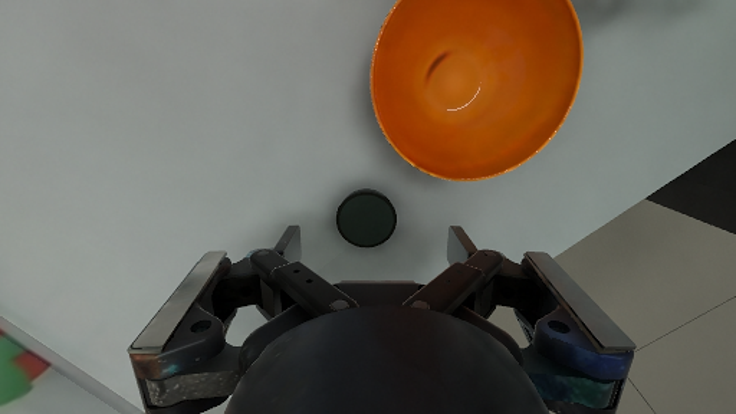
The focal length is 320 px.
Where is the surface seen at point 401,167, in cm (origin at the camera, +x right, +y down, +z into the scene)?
(2.6, -3.0, 24.6)

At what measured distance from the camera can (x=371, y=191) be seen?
24.0 centimetres

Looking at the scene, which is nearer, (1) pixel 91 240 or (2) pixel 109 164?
(2) pixel 109 164

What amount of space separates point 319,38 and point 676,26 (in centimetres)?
23.7

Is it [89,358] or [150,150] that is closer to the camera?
[150,150]

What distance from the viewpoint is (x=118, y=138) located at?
239mm

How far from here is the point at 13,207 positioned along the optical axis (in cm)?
25.6

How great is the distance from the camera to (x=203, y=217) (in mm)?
260

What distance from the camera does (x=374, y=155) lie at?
0.798ft

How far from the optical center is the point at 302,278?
0.115 meters

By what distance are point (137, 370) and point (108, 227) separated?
230 mm

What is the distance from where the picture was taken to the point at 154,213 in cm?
25.8

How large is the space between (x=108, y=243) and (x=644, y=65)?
1.397 ft

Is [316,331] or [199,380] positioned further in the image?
[199,380]

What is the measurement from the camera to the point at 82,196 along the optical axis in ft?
0.831

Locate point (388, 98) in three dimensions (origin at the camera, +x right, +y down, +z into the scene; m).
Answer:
(0.013, -0.068, 0.202)

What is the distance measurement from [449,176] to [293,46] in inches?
5.32
